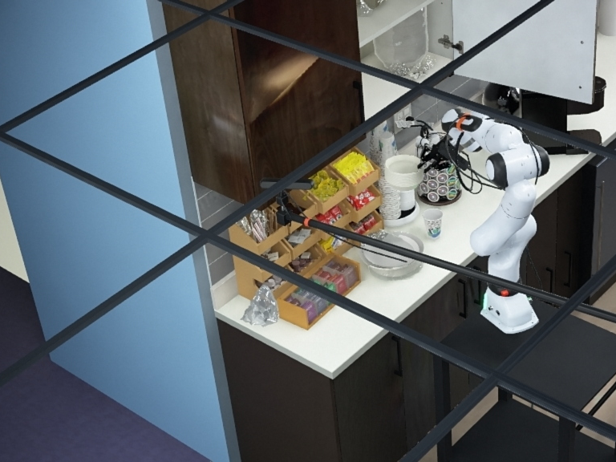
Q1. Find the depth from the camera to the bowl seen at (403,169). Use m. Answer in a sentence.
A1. It's about 4.84 meters away.

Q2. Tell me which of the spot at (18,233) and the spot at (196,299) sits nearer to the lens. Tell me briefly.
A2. Closer: the spot at (196,299)

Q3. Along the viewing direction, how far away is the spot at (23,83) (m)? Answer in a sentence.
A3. The spot at (23,83) sits about 5.00 meters away.

